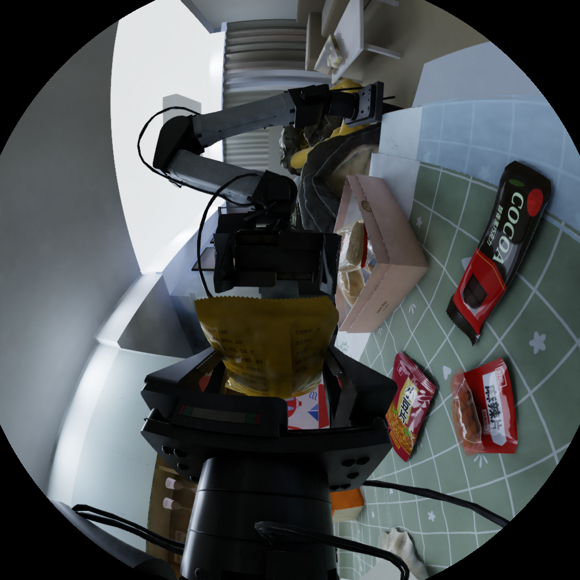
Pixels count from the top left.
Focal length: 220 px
<question>What depth would a depth sensor at the camera report for the small wrapped snack at pixel (462, 419)?</question>
<answer>0.112 m.</answer>
<question>Nearer to camera: the pink cardboard box at pixel (402, 250), or the chocolate bar at pixel (508, 227)?</question>
<answer>The chocolate bar is nearer.</answer>
<question>Estimate how far from the lens the yellow snack packet at pixel (269, 353) is.</question>
<answer>The depth is 0.123 m.</answer>
<question>From the chocolate bar at pixel (508, 227), how far is the yellow snack packet at pixel (269, 353)?</question>
<answer>Estimated: 0.179 m.</answer>
